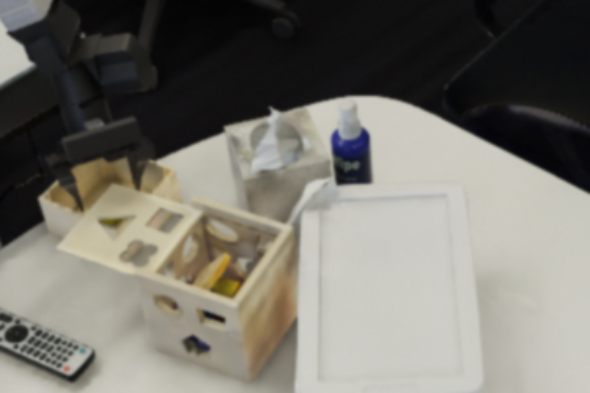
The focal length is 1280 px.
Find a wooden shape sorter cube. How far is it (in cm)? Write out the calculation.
Pixel: (239, 343)
Endpoints: (154, 347), (205, 199)
Span in pixels = √((205 − 154)² + (347 − 199)²) = 157 px
Real span ≈ 19.2 cm
Distance from the camera = focal length × real span ÷ span in pixels = 1280 × 19.2 ÷ 157 = 156.5 cm
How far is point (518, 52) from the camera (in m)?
2.213
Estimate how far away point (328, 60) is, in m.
3.208
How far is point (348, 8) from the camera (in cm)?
336.1
